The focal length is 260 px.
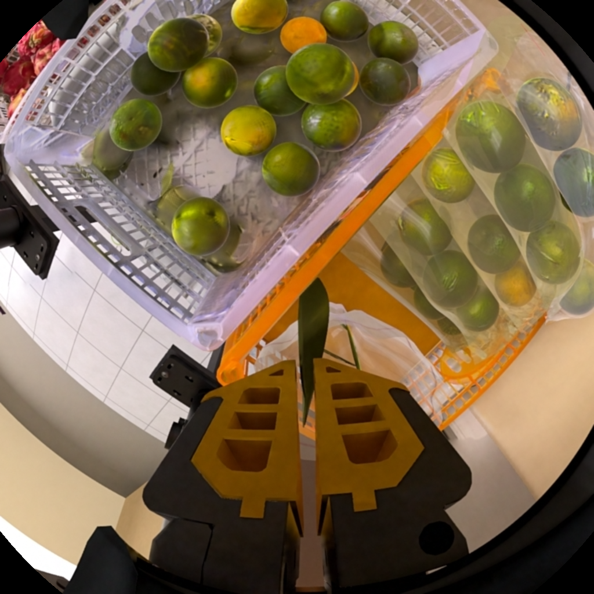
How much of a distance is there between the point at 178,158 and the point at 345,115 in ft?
0.610

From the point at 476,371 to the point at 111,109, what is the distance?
1.921 feet

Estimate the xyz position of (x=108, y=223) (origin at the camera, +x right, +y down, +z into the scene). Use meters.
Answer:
(-0.173, -0.068, 0.189)

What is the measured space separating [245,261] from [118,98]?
275mm

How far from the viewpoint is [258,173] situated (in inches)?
10.45

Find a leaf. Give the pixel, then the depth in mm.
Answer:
(309, 301), 94 mm

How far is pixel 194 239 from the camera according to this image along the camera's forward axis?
0.741ft

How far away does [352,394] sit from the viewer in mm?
74

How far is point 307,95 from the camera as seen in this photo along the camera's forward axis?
6.80 inches

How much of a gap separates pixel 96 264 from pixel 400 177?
0.239 metres

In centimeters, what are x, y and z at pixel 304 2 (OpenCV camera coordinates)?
(1.0, -38.3, 18.0)

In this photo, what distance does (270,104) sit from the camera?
0.679ft

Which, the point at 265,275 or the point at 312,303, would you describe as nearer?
the point at 312,303

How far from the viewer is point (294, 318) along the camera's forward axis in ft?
1.106

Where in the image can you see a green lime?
(202, 236)

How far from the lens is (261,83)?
7.54 inches

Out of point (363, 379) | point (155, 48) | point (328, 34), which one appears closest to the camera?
point (363, 379)

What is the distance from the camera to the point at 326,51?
0.460ft
